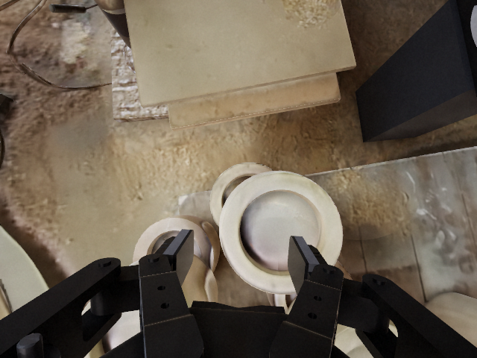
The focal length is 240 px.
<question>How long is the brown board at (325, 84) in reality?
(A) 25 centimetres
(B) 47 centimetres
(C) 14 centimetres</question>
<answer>A</answer>
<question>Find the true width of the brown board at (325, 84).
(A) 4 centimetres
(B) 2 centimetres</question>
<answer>A</answer>
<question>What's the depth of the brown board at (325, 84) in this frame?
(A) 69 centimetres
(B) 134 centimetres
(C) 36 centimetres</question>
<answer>C</answer>
